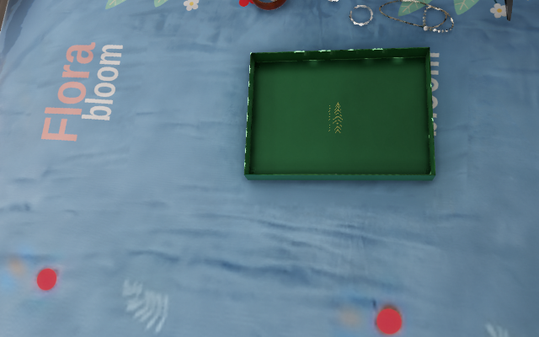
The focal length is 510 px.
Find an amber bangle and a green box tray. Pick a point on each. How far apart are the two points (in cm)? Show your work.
Amber bangle: at (263, 6), depth ~ 93.8 cm
Green box tray: at (355, 133), depth ~ 86.3 cm
Difference in the image plane ~ 28.4 cm
Depth difference = 93.8 - 86.3 = 7.5 cm
Straight-line distance = sqrt(difference in the image plane**2 + depth difference**2) = sqrt(28.4**2 + 7.5**2) = 29.4 cm
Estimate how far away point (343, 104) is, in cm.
88.0
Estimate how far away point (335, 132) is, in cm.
86.8
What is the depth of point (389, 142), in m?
0.851
